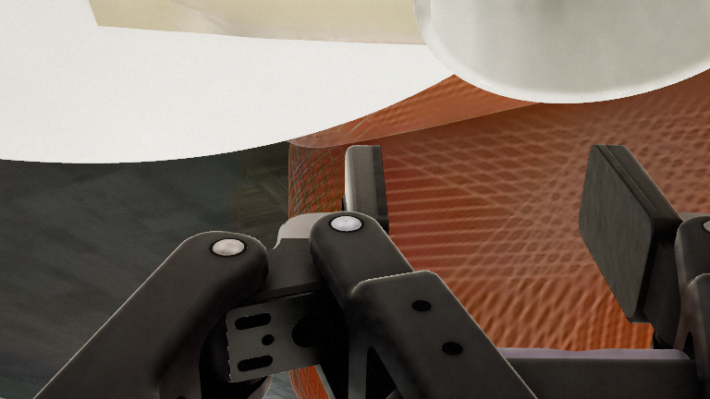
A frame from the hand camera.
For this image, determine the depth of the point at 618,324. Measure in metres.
roughly 0.818 m
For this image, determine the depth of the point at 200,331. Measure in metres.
roughly 0.103 m
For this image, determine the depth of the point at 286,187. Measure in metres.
roughly 2.062 m
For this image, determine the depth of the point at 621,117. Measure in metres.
roughly 0.909 m
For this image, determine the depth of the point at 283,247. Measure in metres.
roughly 0.129 m
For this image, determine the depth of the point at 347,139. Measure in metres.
roughly 1.006 m
